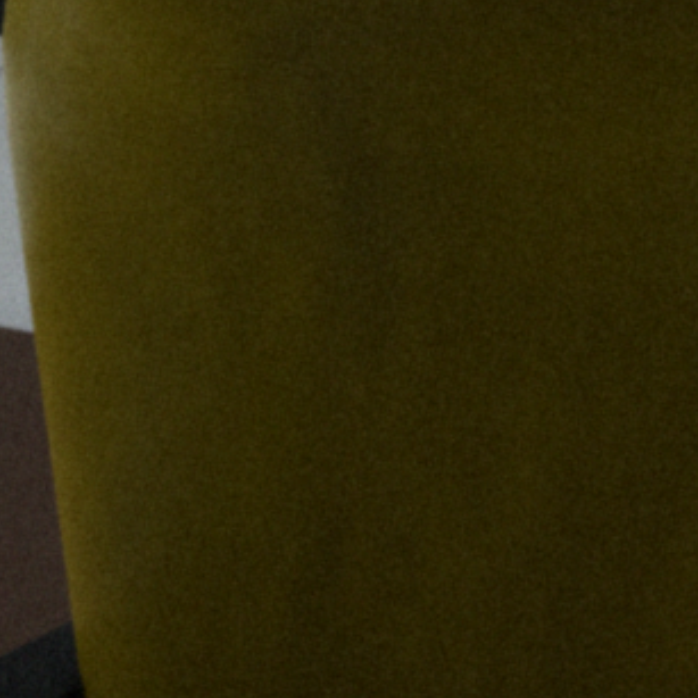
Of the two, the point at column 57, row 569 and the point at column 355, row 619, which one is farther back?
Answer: The point at column 57, row 569.
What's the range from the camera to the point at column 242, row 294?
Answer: 4.6 centimeters.
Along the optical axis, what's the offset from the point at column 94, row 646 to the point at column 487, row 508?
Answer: -2.2 centimeters.
